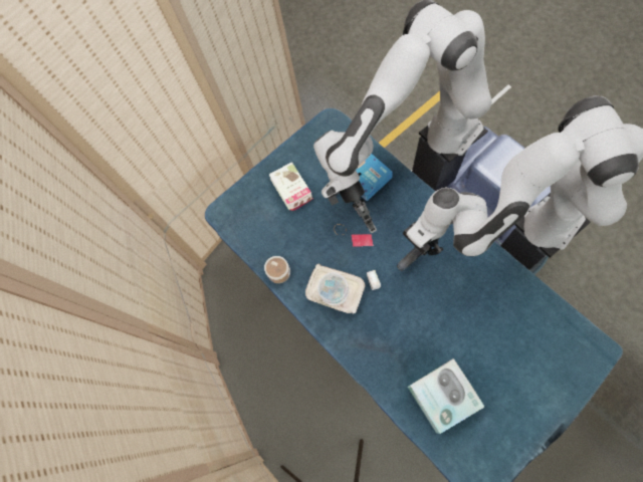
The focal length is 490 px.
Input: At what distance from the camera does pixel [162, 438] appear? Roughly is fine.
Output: 135 centimeters
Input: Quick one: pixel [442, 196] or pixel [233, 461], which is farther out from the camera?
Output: Pixel [233, 461]
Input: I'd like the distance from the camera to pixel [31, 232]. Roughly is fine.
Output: 112 centimeters
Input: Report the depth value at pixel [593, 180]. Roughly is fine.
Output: 113 centimeters
